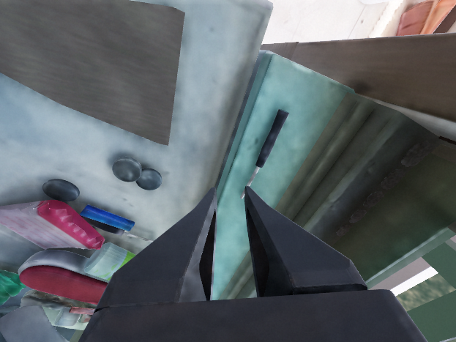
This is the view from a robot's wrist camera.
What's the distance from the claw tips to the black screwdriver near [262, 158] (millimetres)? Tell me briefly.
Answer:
35 mm, roughly.
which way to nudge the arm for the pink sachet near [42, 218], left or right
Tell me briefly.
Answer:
Hmm, left.
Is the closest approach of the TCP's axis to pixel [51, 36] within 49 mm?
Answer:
no
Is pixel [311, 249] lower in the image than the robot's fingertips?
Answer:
Yes.
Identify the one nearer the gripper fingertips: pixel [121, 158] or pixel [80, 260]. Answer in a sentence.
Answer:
Pixel [121, 158] is nearest.
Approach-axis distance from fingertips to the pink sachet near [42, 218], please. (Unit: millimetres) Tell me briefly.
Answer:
7 mm ahead.
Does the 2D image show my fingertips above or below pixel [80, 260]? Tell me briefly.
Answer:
The fingertips appear above pixel [80, 260] in the 2D image.
